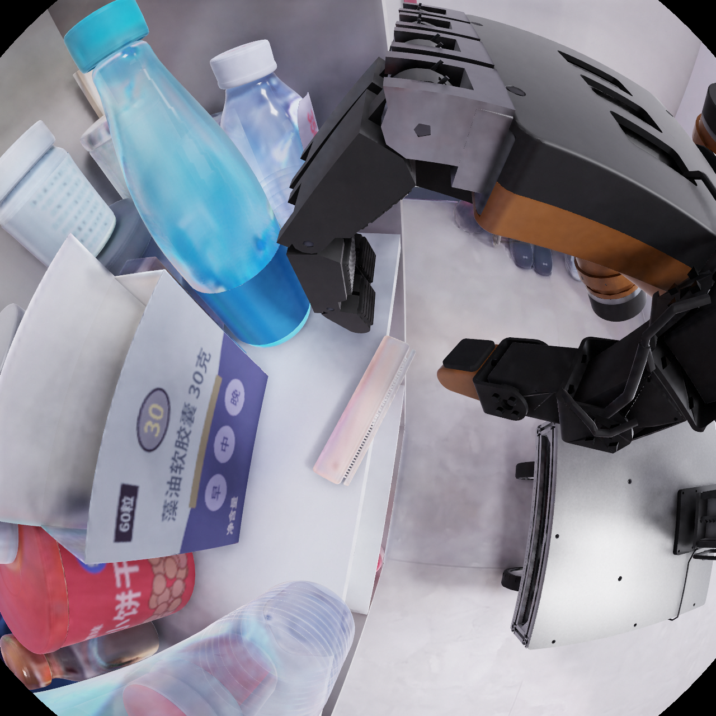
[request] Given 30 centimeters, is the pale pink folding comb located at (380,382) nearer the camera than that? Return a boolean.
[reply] true
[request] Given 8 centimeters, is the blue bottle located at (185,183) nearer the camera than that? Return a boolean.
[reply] false
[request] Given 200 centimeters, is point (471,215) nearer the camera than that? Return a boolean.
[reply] true
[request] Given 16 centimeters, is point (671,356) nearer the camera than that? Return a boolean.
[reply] true
